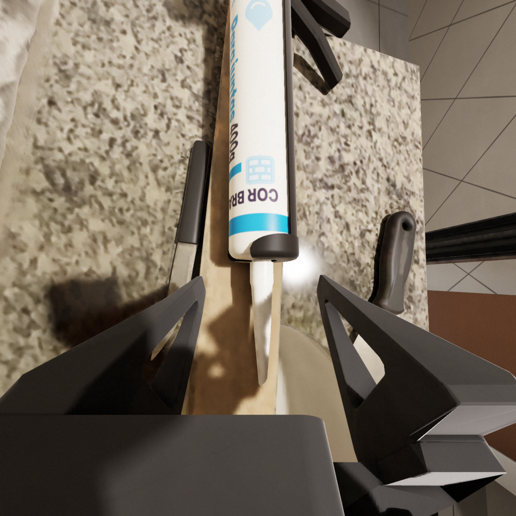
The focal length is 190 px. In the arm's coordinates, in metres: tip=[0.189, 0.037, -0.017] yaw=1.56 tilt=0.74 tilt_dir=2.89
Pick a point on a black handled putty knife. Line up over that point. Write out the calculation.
Black handled putty knife: at (400, 244)
Where the gripper would land: (257, 282)
Error right in the image ~ 0.165 m
Error up in the image ~ 0.038 m
Image right, in the arm's axes = (cos(yaw), sin(yaw)) = (cos(1.56), sin(1.56)) = (0.011, 1.000)
Image up, in the arm's axes = (-sin(yaw), cos(yaw)) = (-1.000, 0.011)
Move = error right * image right + error up * image up = 0.165 * (0.011, 1.000) + 0.038 * (-1.000, 0.011) = (-0.036, 0.165) m
Target = tip + move = (0.189, 0.037) + (-0.036, 0.165) = (0.153, 0.202) m
Distance to move = sqrt((-0.036)**2 + 0.165**2) = 0.169 m
Lined up to begin with (within 0.02 m)? 0.169 >= 0.02, so no
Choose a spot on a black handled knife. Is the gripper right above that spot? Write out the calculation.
Black handled knife: at (180, 275)
Where the gripper would land: (257, 282)
Error right in the image ~ -0.059 m
Error up in the image ~ 0.006 m
Image right, in the arm's axes = (cos(yaw), sin(yaw)) = (cos(1.56), sin(1.56)) = (0.011, 1.000)
Image up, in the arm's axes = (-sin(yaw), cos(yaw)) = (-1.000, 0.011)
Move = error right * image right + error up * image up = -0.059 * (0.011, 1.000) + 0.006 * (-1.000, 0.011) = (-0.007, -0.059) m
Target = tip + move = (0.189, 0.037) + (-0.007, -0.059) = (0.182, -0.022) m
Distance to move = sqrt((-0.007)**2 + (-0.059)**2) = 0.059 m
Lined up (within 0.02 m)? 0.059 >= 0.02, so no
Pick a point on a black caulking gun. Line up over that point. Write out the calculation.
Black caulking gun: at (300, 17)
Where the gripper would land: (257, 282)
Error right in the image ~ 0.047 m
Error up in the image ~ 0.253 m
Image right, in the arm's axes = (cos(yaw), sin(yaw)) = (cos(1.56), sin(1.56)) = (0.011, 1.000)
Image up, in the arm's axes = (-sin(yaw), cos(yaw)) = (-1.000, 0.011)
Move = error right * image right + error up * image up = 0.047 * (0.011, 1.000) + 0.253 * (-1.000, 0.011) = (-0.252, 0.050) m
Target = tip + move = (0.189, 0.037) + (-0.252, 0.050) = (-0.063, 0.087) m
Distance to move = sqrt((-0.252)**2 + 0.050**2) = 0.257 m
Lined up to begin with (within 0.02 m)? 0.257 >= 0.02, so no
